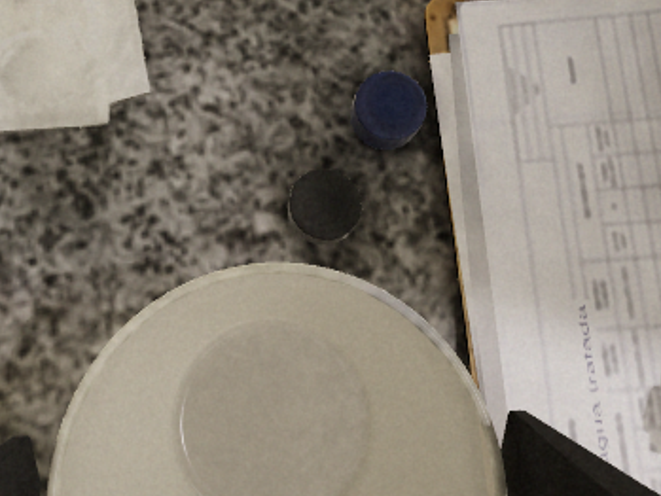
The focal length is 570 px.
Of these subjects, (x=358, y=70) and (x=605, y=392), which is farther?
(x=358, y=70)

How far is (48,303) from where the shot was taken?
190 mm

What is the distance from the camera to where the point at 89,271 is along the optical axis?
193mm

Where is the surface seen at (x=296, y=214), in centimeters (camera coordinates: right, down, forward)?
(-1.2, -1.1, 19.0)

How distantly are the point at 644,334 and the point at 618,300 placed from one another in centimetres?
1.3

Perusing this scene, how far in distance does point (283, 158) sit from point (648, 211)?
0.415ft

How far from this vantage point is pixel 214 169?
203 mm

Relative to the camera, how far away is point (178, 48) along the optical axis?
0.208m

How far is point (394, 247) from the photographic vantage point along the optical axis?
0.206 metres

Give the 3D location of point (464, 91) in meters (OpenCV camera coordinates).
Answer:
(0.048, -0.057, 0.207)

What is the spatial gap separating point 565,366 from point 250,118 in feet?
0.449

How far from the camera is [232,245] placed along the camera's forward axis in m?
0.200

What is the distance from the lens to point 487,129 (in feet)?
0.672

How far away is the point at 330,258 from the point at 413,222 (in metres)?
0.033

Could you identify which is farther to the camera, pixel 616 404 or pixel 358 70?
pixel 358 70

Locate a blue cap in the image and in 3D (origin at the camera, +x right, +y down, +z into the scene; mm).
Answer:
(375, 122), at (16, -44, 197)

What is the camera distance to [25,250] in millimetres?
192
